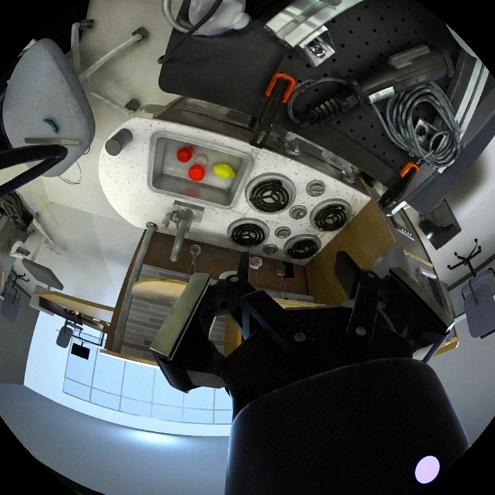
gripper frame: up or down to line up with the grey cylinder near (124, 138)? Up.
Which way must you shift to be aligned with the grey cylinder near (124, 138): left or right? Left.
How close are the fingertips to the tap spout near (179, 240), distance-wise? ~31.0 centimeters.
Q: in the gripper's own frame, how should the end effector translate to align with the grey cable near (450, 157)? Right: 27.1 centimeters, up: 12.6 centimeters.
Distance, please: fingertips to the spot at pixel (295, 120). ~18.6 centimeters.
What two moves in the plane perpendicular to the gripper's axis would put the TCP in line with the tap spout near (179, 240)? Left: 19.1 centimeters, down: 8.4 centimeters.
